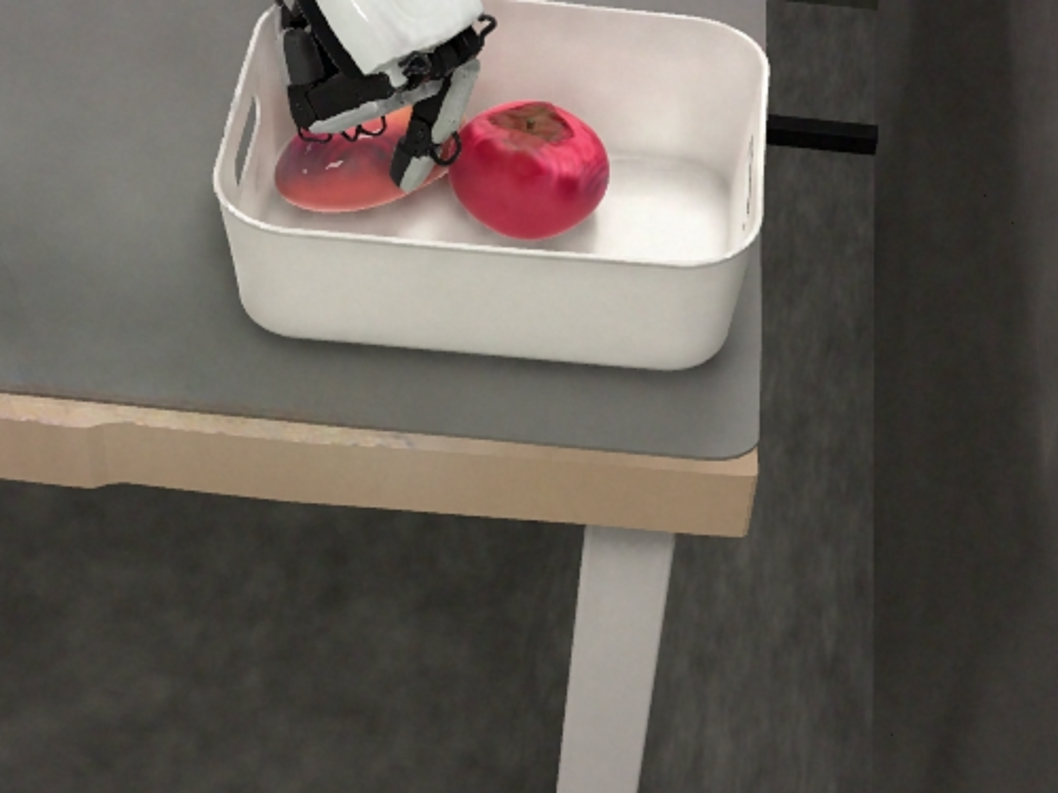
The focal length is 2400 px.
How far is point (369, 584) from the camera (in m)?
2.190
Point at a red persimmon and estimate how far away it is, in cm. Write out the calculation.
Location: (546, 187)
Edge pixels: (475, 116), (580, 221)
Size in the image = sqrt((580 - 475)^2 + (221 - 116)^2) = 148 px
Actual size ≈ 8.2 cm
Distance = focal length * actual size / size in the image = 2400 * 8.2 / 148 = 133.0 cm
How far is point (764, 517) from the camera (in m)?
2.263
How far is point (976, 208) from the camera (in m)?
1.819
